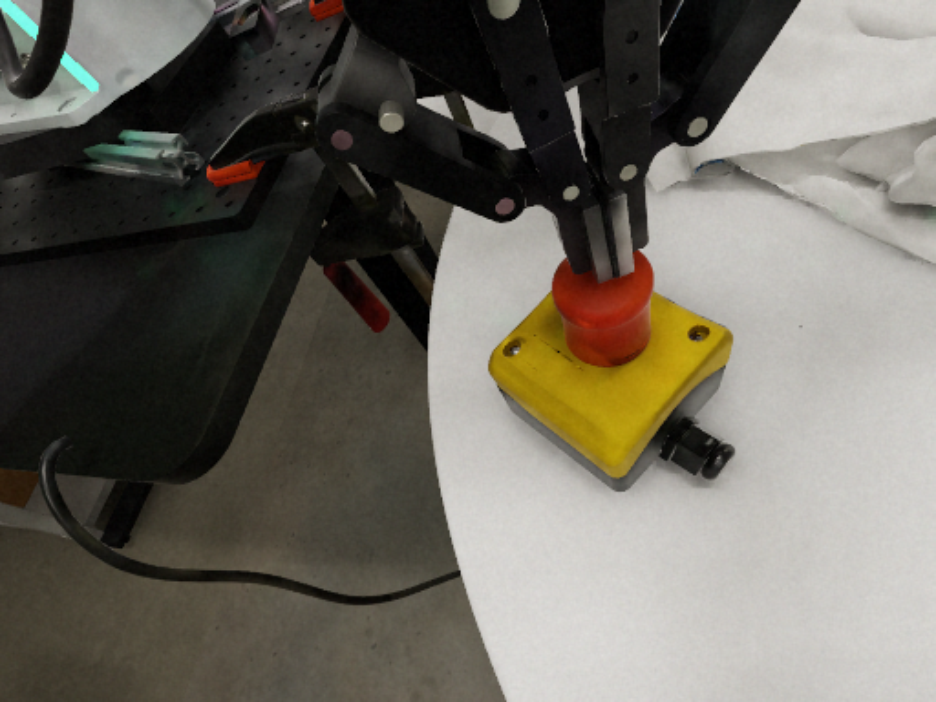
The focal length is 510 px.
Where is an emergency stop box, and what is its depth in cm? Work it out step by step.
Pixel: (613, 377)
Edges: (539, 303), (734, 454)
Size in the image = √((734 − 539)² + (454 − 303)²) = 247 px
Actual size ≈ 10.2 cm
Distance from the camera = focal length × actual size / size in the image = 510 × 10.2 / 247 = 21.1 cm
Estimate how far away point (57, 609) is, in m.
1.191
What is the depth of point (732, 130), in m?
0.289
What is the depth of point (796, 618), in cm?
19.2
